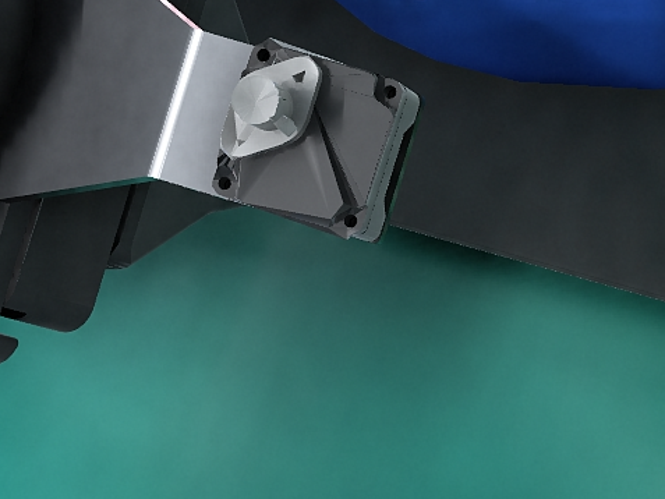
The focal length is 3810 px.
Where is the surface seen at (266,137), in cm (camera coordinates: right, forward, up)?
(-1.0, 59.2, 1.7)

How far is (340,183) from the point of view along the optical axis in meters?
0.592

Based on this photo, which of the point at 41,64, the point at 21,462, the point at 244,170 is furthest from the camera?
the point at 21,462

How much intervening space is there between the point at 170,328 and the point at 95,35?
12.0cm

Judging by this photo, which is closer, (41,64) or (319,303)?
(41,64)

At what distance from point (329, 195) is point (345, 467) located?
14.8cm

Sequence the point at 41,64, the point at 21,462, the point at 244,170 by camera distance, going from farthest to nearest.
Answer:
the point at 21,462, the point at 41,64, the point at 244,170

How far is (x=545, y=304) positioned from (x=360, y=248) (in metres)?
0.038

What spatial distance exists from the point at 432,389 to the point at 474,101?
59 millimetres

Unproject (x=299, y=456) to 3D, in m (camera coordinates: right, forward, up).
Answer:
(-0.006, 0.731, -0.040)

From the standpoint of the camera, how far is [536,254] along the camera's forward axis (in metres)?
0.740

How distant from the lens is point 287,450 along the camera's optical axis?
2.399ft

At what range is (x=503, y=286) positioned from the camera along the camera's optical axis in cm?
74.6

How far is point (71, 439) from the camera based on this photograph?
0.730m

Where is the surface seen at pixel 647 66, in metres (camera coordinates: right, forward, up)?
(0.061, 0.744, 0.036)

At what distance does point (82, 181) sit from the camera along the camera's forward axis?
0.626 m

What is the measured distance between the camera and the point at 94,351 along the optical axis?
73.7cm

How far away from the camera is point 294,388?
73.6 centimetres

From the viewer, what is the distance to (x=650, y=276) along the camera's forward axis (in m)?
0.739

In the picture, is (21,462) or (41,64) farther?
(21,462)

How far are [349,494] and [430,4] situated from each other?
0.310 ft

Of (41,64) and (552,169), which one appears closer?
(41,64)

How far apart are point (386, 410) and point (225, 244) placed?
0.151ft
